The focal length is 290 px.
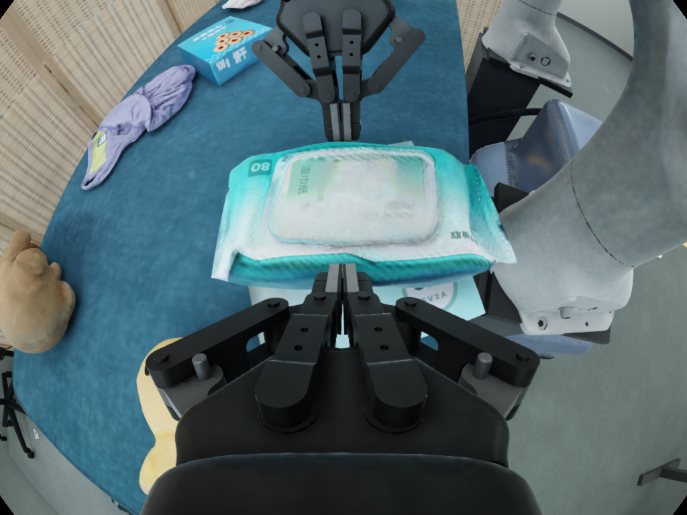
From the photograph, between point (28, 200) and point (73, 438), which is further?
point (28, 200)

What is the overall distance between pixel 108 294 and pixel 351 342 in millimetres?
368

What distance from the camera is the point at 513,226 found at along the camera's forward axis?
0.256 m

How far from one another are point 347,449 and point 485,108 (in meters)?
0.727

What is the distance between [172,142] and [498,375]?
487 mm

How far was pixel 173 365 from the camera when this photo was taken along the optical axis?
0.235 ft

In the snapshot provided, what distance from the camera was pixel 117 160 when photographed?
0.372 metres

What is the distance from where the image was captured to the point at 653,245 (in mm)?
112

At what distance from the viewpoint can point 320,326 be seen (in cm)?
8.6

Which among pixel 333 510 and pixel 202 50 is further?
pixel 202 50

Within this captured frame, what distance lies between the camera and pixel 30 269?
20.7cm

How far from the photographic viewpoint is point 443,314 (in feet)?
0.328

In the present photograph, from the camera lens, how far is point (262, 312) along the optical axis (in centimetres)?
10.3

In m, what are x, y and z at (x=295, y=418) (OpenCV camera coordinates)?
(-0.010, 0.035, 0.055)

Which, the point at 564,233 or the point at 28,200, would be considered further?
the point at 28,200

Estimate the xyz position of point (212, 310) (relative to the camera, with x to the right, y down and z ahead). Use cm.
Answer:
(-14.4, 5.8, 29.0)
